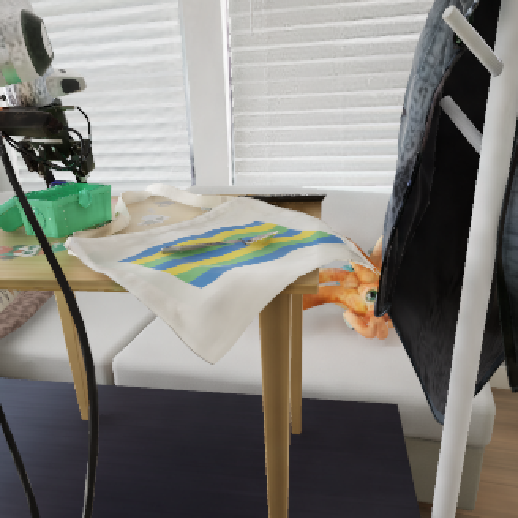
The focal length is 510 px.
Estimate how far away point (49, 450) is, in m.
1.114
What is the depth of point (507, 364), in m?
0.781
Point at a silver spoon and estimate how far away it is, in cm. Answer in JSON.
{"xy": [258, 239], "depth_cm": 65.3}
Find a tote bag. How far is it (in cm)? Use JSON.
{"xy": [217, 294], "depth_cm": 52.3}
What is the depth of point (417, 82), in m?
0.741
